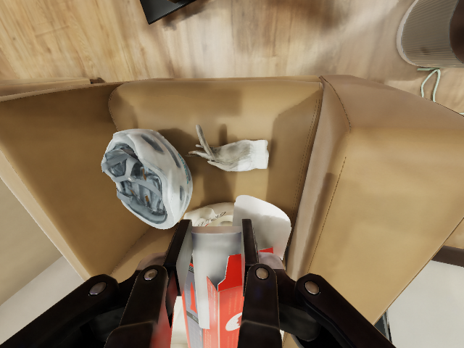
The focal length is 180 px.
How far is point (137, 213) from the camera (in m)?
0.481
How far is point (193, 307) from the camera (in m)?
0.156
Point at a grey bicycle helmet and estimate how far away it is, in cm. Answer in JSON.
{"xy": [162, 166], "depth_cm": 37.3}
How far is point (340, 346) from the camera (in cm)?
6.6
